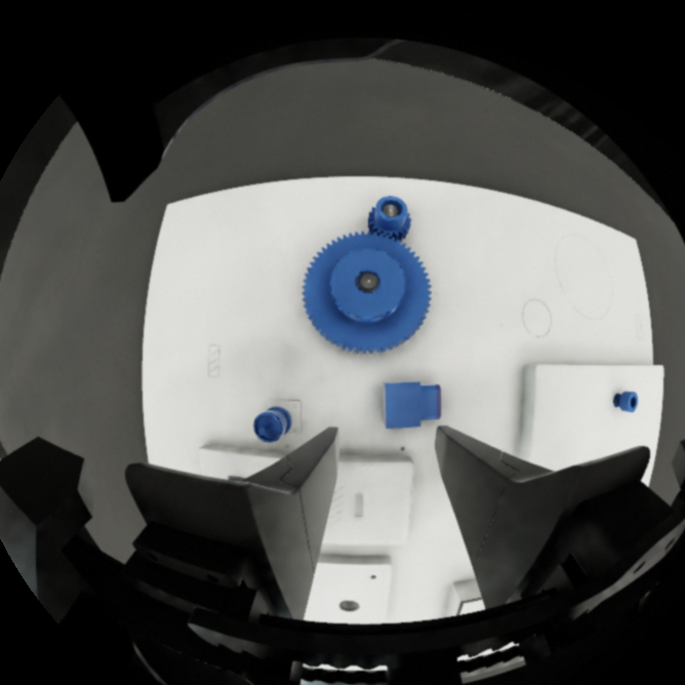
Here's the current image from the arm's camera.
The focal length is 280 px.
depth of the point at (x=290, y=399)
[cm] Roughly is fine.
14 cm, roughly.
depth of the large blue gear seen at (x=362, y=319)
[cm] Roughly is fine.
12 cm, roughly.
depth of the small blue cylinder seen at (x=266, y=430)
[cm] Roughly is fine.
10 cm, roughly.
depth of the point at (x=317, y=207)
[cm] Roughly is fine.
15 cm, roughly.
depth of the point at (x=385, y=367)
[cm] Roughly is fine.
14 cm, roughly.
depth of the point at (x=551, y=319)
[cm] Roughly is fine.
13 cm, roughly.
